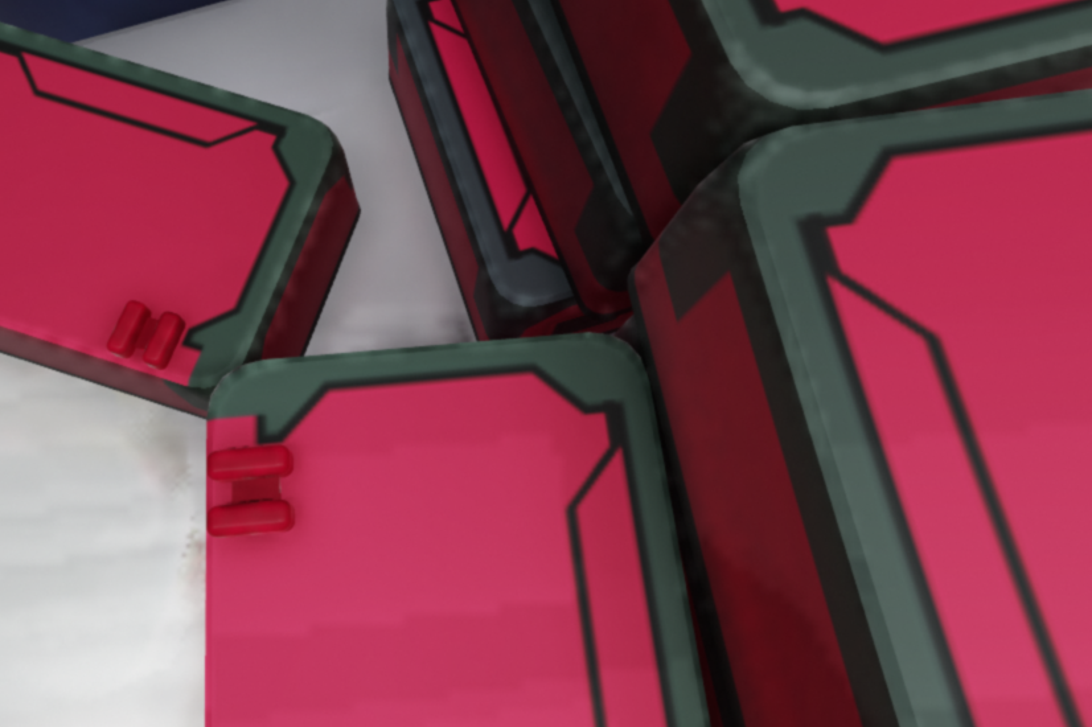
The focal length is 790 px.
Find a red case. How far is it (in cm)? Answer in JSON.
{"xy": [23, 238], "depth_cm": 17.6}
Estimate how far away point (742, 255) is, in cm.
9.0
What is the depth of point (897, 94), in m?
0.10
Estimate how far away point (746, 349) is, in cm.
9.2
